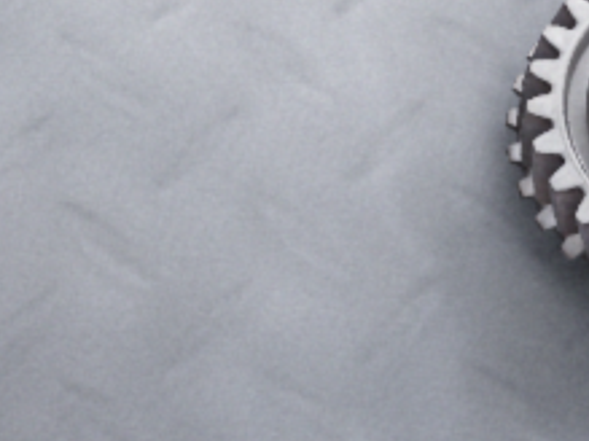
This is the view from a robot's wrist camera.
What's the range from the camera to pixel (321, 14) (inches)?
14.0 inches
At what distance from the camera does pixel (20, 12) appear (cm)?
35.3 centimeters
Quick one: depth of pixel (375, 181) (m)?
0.346 meters
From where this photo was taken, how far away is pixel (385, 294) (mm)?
340 millimeters
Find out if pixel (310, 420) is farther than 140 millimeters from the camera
yes
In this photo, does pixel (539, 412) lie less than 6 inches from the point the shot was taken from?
no
